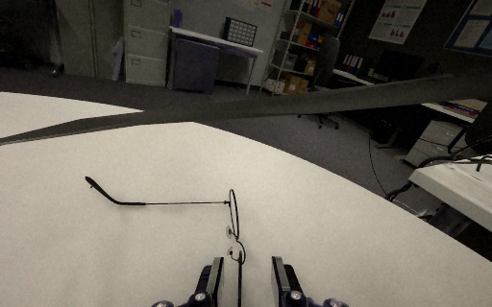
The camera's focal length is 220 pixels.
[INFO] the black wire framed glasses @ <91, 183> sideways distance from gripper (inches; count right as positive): -5
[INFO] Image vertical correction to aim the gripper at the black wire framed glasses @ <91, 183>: up
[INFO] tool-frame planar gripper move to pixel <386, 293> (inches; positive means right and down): (5, 2)
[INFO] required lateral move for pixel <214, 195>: left
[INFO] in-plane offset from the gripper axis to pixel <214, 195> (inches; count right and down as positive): (-2, -1)
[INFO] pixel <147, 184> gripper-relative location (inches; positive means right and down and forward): (-4, -2, 4)
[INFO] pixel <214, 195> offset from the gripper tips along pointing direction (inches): 4
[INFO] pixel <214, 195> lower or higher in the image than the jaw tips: higher
